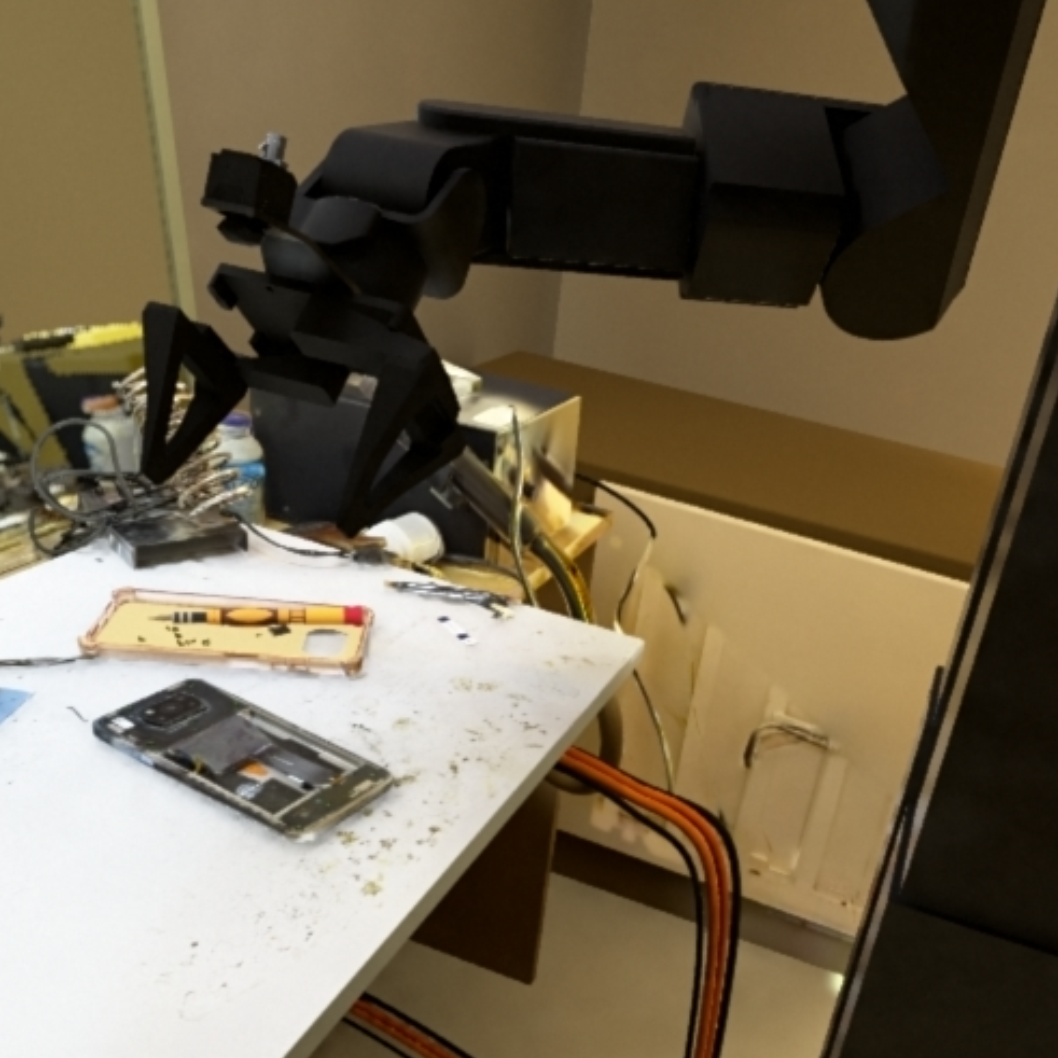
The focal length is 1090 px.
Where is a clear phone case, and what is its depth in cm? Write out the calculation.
Pixel: (223, 651)
Edges: (95, 620), (363, 640)
Apparent span = √((363 − 95)² + (640 − 620)²) = 269 px
Actual span ≈ 17.4 cm
Distance from the camera = focal length × actual span ÷ apparent span = 1090 × 17.4 ÷ 269 = 70.5 cm
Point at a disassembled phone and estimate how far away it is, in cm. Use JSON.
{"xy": [268, 787], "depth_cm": 60.6}
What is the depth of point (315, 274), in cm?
49.2
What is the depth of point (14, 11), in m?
0.779
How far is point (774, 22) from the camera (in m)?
1.910
